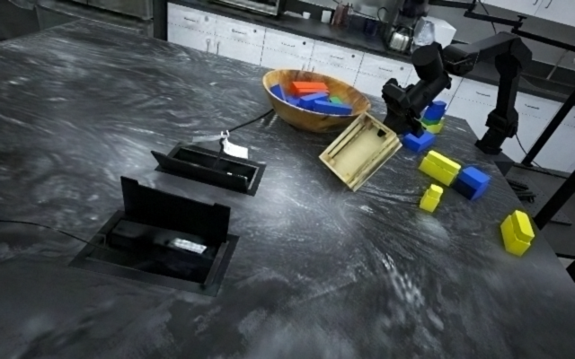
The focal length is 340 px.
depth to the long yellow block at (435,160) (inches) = 37.9
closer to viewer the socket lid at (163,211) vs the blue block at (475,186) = socket lid
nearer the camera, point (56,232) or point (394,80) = point (56,232)
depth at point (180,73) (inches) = 47.1
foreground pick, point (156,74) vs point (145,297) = point (145,297)
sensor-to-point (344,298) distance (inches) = 22.8
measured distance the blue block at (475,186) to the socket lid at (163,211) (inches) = 30.5
